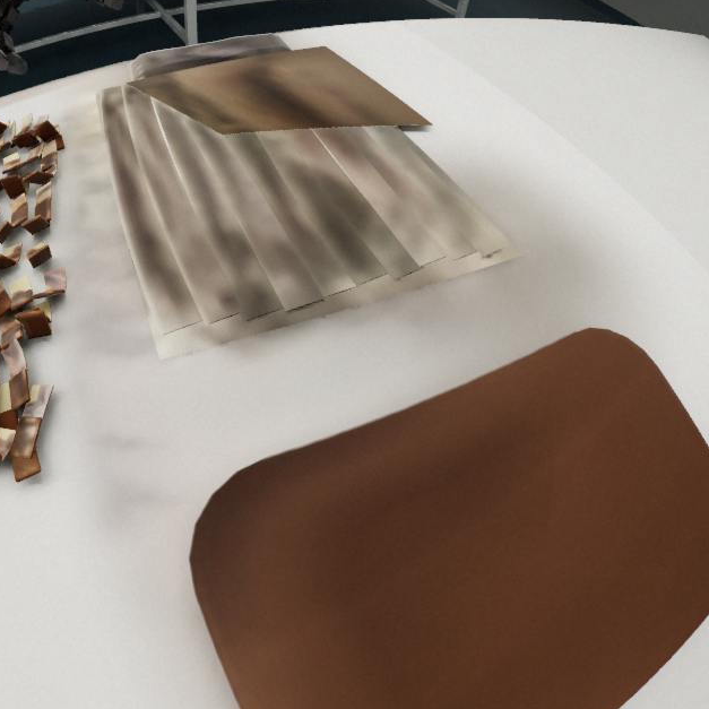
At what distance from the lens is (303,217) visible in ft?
1.07

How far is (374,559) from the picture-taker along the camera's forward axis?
0.20m

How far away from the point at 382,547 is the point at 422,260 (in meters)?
0.20

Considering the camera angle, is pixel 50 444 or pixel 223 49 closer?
pixel 50 444

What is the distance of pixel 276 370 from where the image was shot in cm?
26.9

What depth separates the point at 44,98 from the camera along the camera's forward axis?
1.206 ft

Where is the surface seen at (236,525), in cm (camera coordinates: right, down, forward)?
(-4.8, 7.5, 19.4)

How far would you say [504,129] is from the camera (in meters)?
0.45

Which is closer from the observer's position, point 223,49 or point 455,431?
point 455,431

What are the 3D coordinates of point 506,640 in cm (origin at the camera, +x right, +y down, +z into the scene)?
(7.0, 13.0, 18.6)

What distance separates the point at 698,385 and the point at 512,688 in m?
0.27

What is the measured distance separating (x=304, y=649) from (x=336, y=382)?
0.479 feet

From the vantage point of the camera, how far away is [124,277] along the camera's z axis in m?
0.28

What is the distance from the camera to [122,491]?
0.22 metres

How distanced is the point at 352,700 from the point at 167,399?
0.581ft

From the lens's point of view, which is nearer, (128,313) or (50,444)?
(50,444)

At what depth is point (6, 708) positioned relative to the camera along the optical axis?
14.5cm
